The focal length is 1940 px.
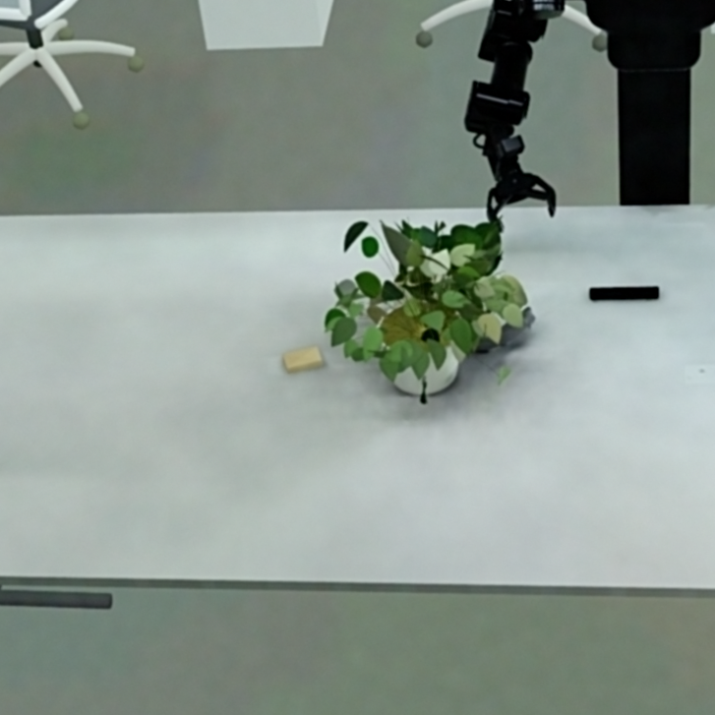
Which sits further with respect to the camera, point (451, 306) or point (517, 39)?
point (517, 39)

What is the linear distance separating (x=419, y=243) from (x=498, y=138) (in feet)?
1.213

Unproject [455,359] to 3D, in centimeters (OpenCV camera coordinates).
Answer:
(20.0, 0.4, 393.8)

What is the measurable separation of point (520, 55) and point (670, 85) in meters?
0.335

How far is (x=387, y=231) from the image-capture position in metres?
3.862

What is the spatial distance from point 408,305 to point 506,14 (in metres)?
0.758

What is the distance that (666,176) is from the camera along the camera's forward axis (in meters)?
4.399

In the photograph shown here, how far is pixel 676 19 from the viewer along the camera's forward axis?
13.002 feet

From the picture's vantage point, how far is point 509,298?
3.852m

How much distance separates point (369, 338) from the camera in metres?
3.773

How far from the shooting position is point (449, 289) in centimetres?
387.2

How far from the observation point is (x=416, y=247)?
3856 millimetres

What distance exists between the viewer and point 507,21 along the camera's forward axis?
4.275m

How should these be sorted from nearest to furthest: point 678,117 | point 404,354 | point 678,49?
1. point 404,354
2. point 678,49
3. point 678,117

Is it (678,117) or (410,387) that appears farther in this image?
(678,117)

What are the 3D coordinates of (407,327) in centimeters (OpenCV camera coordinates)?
(10.2, -6.2, 395.0)

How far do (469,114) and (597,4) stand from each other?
0.360 m
